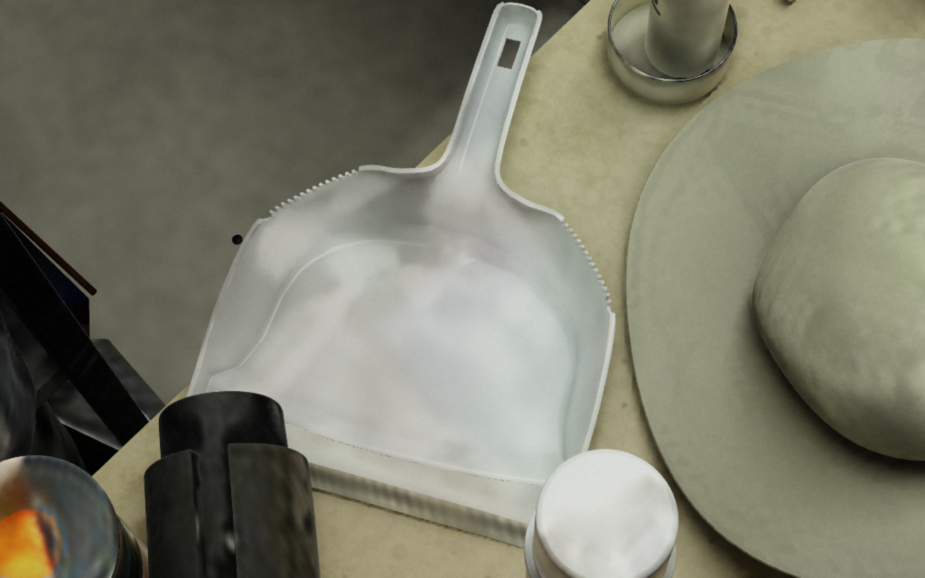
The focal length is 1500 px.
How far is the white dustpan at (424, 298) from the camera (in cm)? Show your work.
True size ≈ 34.0 cm
Edge pixels: (363, 502), (514, 2)
Size in pixels = √((514 − 363)² + (502 − 2)²) = 522 px
Distance = focal length × true size / size in pixels = 1500 × 34.0 / 522 = 97.7 cm
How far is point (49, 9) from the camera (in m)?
2.150
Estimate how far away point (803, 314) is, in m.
0.836
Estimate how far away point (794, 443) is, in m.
0.872
